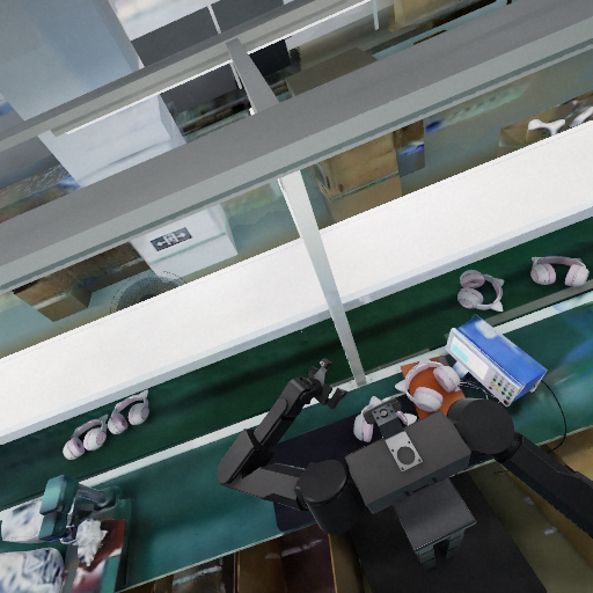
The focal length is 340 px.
Pick the nearer of the blue white test instrument at (482, 360) and the grey post at (323, 277). Answer: grey post
Does the camera see the teal machine at (56, 502) at a greater distance than the spot at (322, 141)? True or false? Answer: True.
Tell me the distance between the camera and the white pink cat ear headphones at (422, 395). (Unit: cm) Answer: 124.9
How much is the distance from the teal machine at (56, 502) to the blue white test instrument at (482, 360) (cm)? Answer: 154.5
